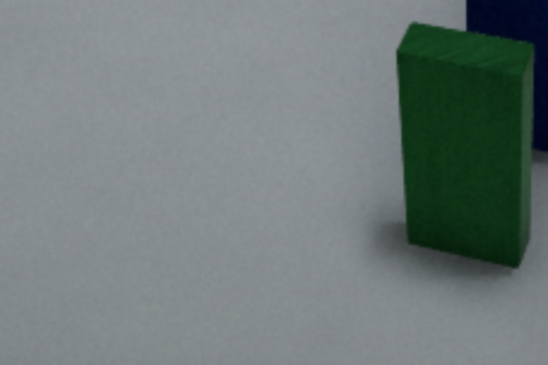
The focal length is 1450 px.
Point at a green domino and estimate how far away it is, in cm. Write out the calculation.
Position in the image: (469, 133)
Endpoints: (401, 145), (531, 145)
Apparent size = 531 - 401 = 130 px
Physical size ≈ 2.0 cm
Depth = focal length * physical size / apparent size = 1450 * 2.0 / 130 = 22.3 cm
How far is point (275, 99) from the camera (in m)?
0.269
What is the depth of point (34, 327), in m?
0.233
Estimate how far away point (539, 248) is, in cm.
23.7
